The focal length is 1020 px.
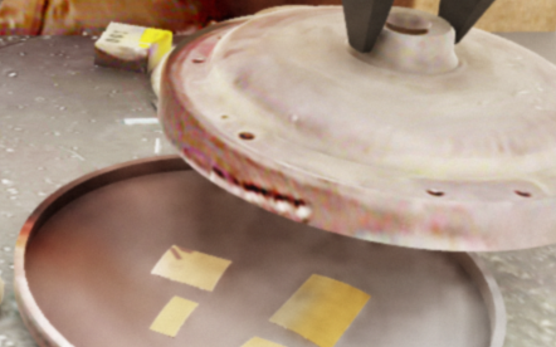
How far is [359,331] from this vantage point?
42.9cm

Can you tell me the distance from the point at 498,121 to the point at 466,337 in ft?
0.28

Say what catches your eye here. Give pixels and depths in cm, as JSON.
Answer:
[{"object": "maroon round disc", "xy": [108, 249], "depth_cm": 44.5}, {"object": "round metal cover", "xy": [388, 174], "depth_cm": 37.9}]

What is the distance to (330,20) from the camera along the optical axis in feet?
1.56

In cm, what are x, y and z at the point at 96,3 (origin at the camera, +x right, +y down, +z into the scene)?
(-12.5, -11.7, 69.5)

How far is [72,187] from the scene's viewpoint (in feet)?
1.51

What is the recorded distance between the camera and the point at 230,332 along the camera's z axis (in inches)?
16.28

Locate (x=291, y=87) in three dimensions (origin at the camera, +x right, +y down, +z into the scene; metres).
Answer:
(0.005, -0.034, 0.405)

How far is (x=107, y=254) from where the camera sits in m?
0.44

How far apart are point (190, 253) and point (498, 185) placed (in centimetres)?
14.4

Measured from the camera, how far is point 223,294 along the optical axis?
17.19 inches

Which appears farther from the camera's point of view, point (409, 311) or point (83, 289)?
point (409, 311)

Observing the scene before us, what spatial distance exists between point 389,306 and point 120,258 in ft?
0.39

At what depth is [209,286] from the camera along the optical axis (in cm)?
43.9

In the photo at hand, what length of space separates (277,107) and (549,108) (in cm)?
10.9

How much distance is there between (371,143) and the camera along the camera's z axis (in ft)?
1.26
